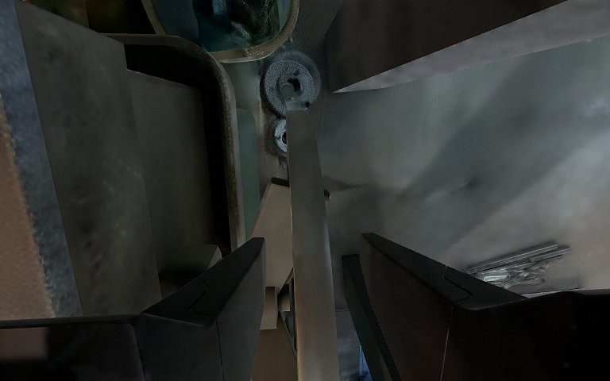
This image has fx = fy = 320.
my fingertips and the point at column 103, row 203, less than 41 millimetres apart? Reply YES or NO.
NO
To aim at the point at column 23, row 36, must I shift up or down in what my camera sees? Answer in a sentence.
To point straight at the point at column 23, row 36, the robot's hand shifts in its camera picture up.
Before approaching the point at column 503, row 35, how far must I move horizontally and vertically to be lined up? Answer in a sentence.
The in-plane displacement between the gripper axis and the point at column 503, row 35 amounts to 133 millimetres right and 85 millimetres up.
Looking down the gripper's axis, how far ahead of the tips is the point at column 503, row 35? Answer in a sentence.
Along the gripper's pointing direction, the point at column 503, row 35 lies ahead of the fingertips by 120 millimetres.
